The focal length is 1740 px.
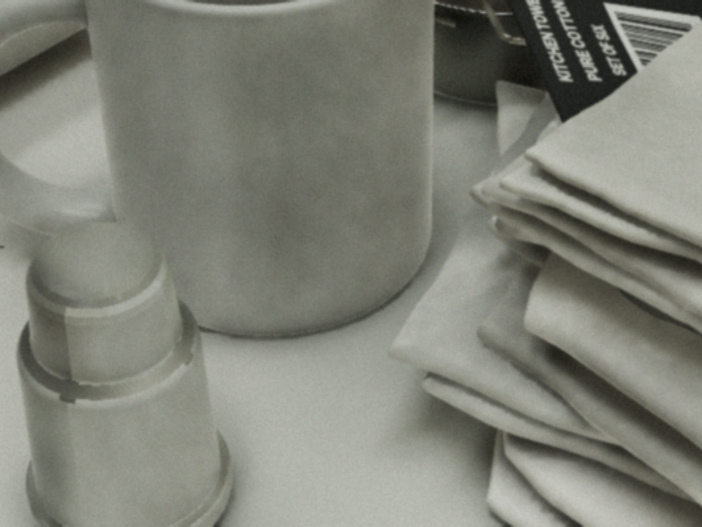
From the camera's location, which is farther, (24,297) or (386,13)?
(24,297)

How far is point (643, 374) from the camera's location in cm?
34.0

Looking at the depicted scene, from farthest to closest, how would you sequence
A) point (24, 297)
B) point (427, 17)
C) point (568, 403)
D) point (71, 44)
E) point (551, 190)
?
point (71, 44)
point (24, 297)
point (427, 17)
point (568, 403)
point (551, 190)

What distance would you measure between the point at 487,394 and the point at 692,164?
0.067 m

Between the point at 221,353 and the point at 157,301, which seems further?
the point at 221,353

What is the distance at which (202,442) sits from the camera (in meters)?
0.368

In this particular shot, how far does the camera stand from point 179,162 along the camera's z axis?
39.6 cm

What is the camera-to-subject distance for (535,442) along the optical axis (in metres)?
0.378

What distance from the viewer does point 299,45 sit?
1.219 feet

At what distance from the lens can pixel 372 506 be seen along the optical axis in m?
0.386

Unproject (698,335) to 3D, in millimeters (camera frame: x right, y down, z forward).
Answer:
(70, 15, 353)

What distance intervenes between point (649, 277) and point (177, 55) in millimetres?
114

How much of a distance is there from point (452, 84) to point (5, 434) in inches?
6.59

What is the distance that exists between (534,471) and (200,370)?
0.074 metres

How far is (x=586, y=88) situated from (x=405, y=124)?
0.044m

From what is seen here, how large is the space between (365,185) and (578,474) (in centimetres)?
8.5

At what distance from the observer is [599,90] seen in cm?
41.0

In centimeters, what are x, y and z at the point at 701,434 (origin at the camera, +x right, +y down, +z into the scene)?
(6.7, 3.2, 33.2)

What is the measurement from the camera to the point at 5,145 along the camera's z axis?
489mm

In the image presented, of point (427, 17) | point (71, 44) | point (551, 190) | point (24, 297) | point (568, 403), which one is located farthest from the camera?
point (71, 44)

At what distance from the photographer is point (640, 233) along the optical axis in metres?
0.328

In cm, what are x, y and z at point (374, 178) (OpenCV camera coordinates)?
(0.6, -2.0, 40.6)

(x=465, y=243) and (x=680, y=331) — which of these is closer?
(x=680, y=331)
